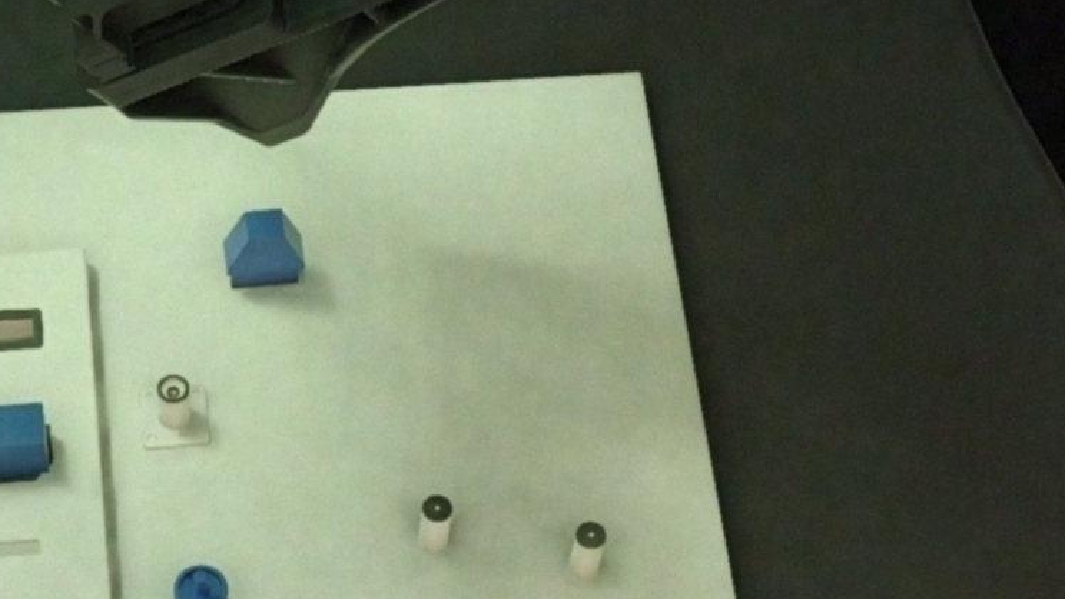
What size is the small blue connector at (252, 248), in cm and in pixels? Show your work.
Physical size ~ 2.1 cm
Opposite edges: (223, 251), (301, 244)
Size in the image = sqrt((301 - 223)**2 + (251 - 244)**2) = 78 px
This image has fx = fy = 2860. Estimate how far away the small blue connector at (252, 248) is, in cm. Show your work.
Distance from the camera = focal length * physical size / size in the image = 2860 * 2.1 / 78 = 77.0 cm
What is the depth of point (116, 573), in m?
0.734
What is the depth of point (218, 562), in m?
0.736
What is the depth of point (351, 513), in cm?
74.4
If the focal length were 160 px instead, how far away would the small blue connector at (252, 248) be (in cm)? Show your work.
Distance from the camera = focal length * physical size / size in the image = 160 * 2.1 / 78 = 4.3 cm
